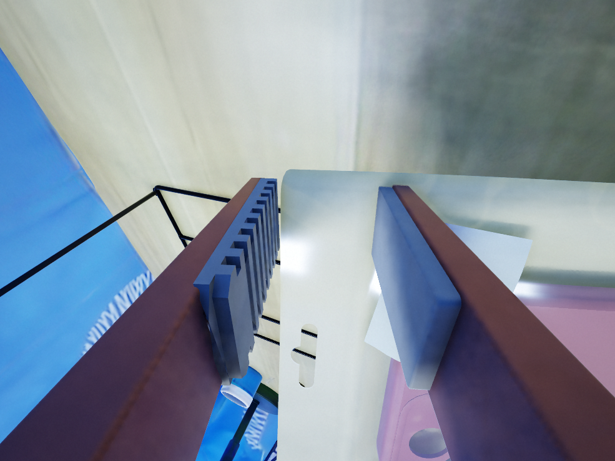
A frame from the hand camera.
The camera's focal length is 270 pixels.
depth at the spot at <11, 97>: 10.0 inches
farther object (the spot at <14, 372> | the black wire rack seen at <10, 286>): the spot at <14, 372>
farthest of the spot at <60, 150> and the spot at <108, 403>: the spot at <60, 150>
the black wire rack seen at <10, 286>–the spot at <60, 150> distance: 6.6 inches
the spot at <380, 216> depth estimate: 2.5 inches
